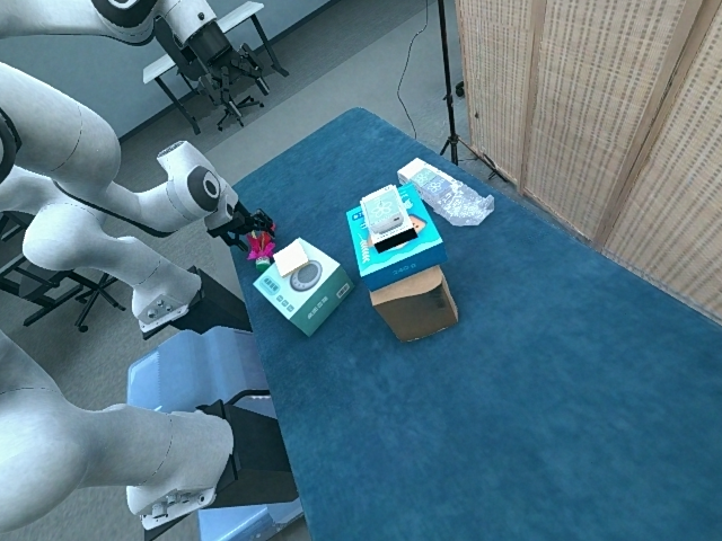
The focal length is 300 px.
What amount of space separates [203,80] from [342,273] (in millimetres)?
506

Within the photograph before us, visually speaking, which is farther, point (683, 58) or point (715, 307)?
point (715, 307)

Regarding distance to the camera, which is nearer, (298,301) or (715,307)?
(298,301)

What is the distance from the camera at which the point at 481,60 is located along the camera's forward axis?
1411 mm

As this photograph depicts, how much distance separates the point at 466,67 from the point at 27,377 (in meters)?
1.91

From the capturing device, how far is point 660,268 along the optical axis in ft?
3.20

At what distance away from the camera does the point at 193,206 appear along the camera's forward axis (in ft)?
1.97

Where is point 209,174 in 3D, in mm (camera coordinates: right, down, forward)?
(-336, -210, 639)

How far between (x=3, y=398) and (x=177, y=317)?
0.55 m

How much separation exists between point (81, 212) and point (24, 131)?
40.0cm

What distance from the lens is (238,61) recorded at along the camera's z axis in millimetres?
648

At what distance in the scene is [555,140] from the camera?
122.8cm

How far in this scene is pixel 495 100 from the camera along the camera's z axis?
1.47 m

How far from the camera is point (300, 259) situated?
68.3cm

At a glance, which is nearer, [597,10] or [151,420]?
[151,420]

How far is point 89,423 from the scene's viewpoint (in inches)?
14.26

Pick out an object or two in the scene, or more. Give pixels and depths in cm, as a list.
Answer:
- cardboard box (436, 310): 53.4 cm
- white product box (392, 237): 46.7 cm
- tripod stand (452, 139): 142.7 cm
- blue cookie box (423, 251): 46.3 cm

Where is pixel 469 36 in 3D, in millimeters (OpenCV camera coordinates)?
(486, -1069, 1396)
